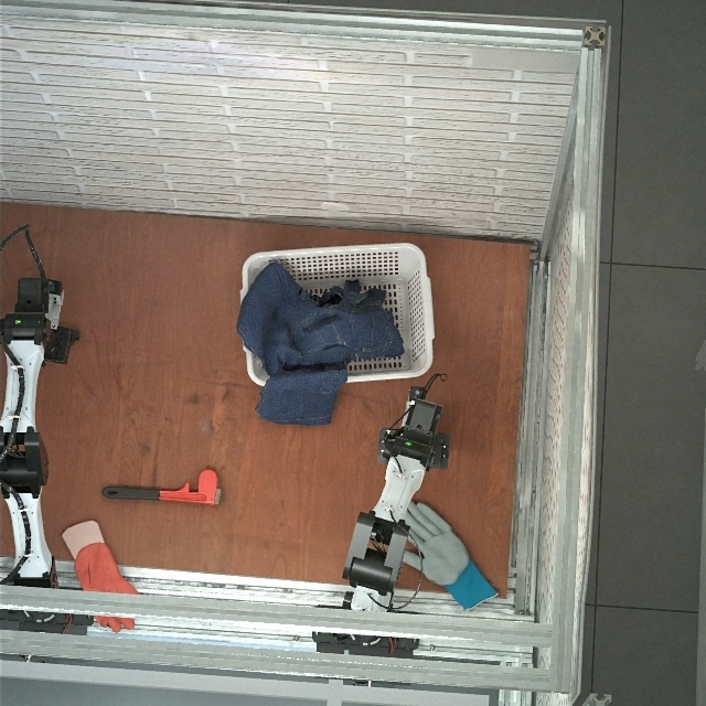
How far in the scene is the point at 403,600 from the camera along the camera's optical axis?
4242 millimetres

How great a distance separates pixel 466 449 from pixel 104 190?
0.86 m

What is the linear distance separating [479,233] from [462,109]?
0.64 m

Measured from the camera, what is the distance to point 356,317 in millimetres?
4204

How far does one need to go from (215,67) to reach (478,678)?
114.6cm

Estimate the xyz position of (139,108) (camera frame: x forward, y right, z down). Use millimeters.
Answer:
(3913, -372, -426)

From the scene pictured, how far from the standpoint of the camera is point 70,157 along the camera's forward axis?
4.19 metres

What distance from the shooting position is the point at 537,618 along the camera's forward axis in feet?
13.97

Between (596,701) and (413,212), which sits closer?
(596,701)

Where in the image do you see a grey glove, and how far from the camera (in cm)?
(466, 578), 421.0 cm

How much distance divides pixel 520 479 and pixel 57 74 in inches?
47.92

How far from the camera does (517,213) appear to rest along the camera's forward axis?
4297mm

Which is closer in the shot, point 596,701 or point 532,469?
point 596,701

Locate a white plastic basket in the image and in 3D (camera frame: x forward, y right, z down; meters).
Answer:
(413, 254), at (4.298, 0.115, -0.189)

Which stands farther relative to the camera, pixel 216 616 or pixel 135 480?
pixel 135 480

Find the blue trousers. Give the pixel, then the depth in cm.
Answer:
(311, 357), 422.3 cm

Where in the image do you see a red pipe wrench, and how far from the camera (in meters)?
(210, 488), 4.255 meters

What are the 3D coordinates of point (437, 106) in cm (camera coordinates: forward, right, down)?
(380.4, 14.3, -41.8)

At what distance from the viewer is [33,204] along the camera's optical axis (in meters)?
4.44

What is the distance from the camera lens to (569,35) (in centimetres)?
344.0

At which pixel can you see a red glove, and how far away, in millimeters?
(85, 543), 4241 millimeters

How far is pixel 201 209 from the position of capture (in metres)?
4.41
